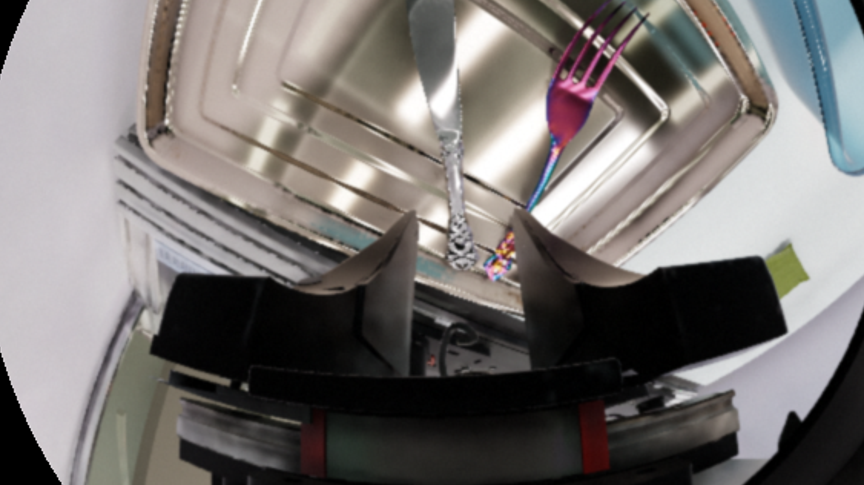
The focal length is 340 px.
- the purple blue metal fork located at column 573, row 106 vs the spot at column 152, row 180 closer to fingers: The purple blue metal fork located at column 573, row 106
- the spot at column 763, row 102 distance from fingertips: 19.9 centimetres
